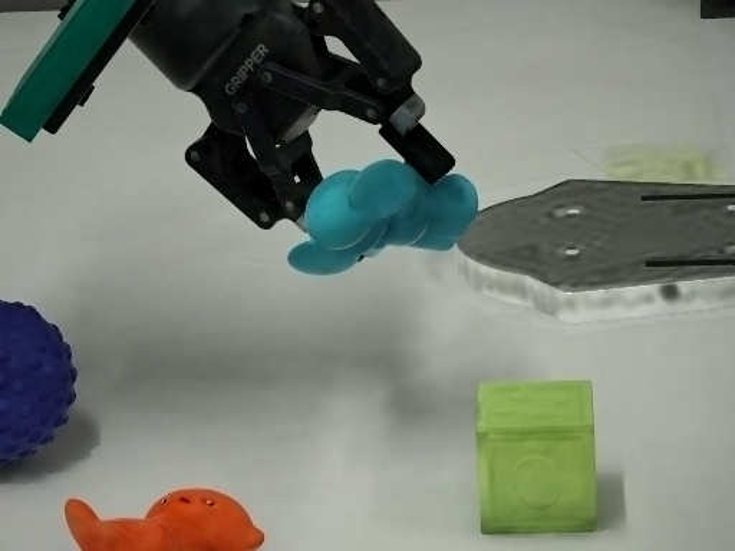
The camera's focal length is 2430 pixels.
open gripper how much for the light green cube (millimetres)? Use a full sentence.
The breadth of the light green cube is about 55 millimetres.
